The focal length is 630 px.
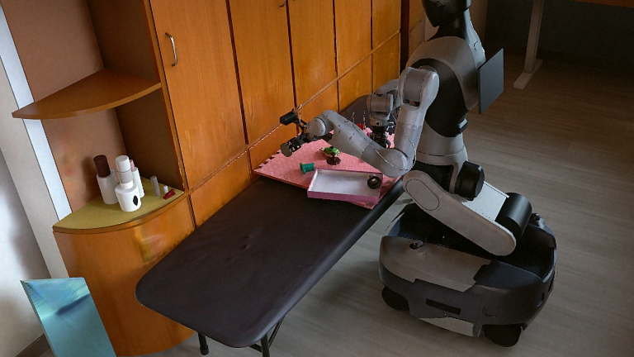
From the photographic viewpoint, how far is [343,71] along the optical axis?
3338 mm

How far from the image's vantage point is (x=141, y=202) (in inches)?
96.15

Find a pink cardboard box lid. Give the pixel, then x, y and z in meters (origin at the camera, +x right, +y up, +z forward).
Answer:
(342, 184), at (0.109, -0.027, 2.712)

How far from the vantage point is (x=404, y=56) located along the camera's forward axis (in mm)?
3915

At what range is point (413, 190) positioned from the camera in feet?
8.35

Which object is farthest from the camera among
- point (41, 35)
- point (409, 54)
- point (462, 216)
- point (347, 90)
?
point (409, 54)

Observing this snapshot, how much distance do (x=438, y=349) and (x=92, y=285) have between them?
1437 millimetres

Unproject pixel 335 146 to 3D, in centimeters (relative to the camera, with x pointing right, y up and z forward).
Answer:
(6.9, 11.9, 234.9)

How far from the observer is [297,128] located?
310.4cm

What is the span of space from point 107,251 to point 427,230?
1407 millimetres

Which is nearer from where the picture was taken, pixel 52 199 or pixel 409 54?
pixel 52 199

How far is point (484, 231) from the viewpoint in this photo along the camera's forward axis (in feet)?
8.13

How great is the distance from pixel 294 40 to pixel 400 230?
3.285 feet

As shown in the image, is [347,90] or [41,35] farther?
[347,90]

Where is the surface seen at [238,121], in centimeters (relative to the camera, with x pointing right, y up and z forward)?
(-33.4, 24.3, 266.1)

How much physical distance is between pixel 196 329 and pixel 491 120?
9.096 feet

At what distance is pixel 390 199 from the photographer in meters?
2.69

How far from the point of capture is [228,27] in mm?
2451
